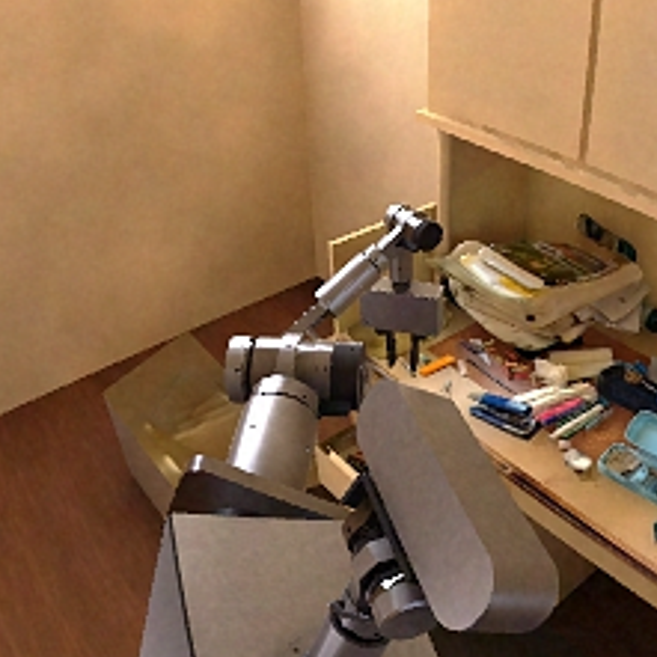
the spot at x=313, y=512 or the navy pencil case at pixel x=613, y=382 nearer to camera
the spot at x=313, y=512
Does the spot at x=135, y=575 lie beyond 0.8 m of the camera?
yes
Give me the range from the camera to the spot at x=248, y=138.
around 2.71 m
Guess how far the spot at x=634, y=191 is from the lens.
around 1.08 m
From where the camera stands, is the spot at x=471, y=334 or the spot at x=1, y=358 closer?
the spot at x=471, y=334
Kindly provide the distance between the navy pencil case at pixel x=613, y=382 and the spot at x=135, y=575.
around 1.43 m
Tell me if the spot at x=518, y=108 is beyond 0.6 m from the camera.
yes
